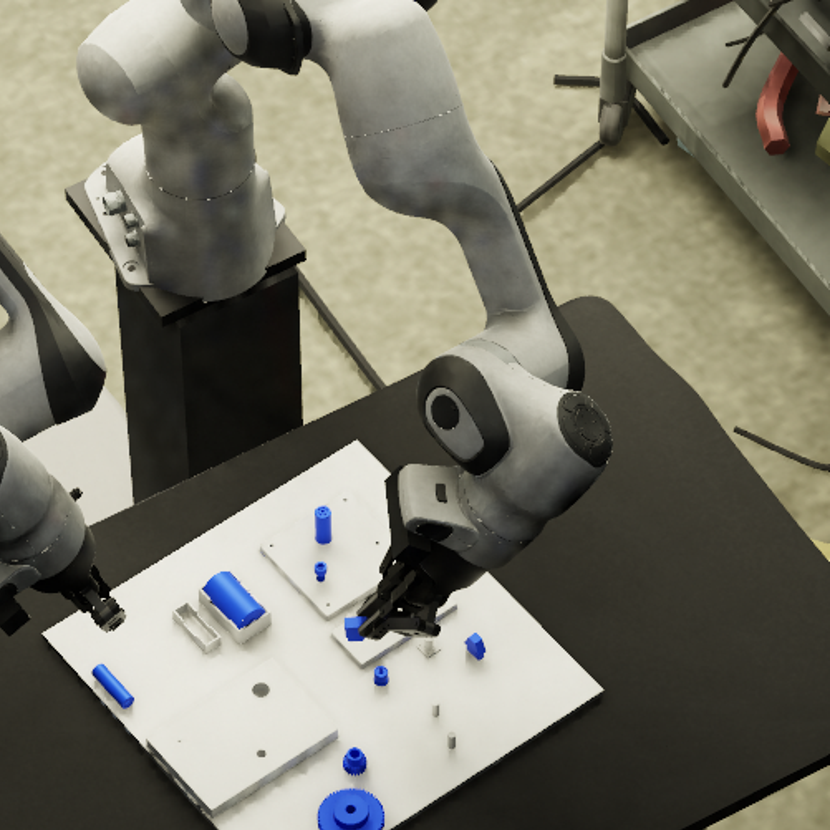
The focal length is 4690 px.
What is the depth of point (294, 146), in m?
5.98
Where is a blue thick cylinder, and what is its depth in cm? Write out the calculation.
Pixel: (222, 585)
Opposite edges: (210, 578), (253, 621)
Span in the image = sqrt((253 - 210)^2 + (621 - 578)^2) = 61 px
Actual span ≈ 6.0 cm
Distance = focal length * actual span / span in the image = 4690 * 6.0 / 61 = 461.3 cm
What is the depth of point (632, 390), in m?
4.68
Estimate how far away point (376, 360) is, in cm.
575.9
